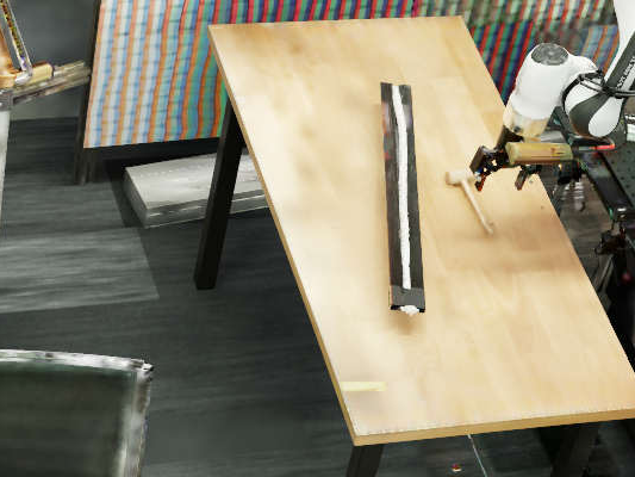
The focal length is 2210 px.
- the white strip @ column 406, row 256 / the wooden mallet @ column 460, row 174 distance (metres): 0.34
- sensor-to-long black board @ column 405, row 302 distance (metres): 4.26
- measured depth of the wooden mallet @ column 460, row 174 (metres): 4.61
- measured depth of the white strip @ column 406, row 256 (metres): 4.34
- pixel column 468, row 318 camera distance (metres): 4.34
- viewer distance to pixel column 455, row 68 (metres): 4.91
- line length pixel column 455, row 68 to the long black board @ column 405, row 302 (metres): 0.83
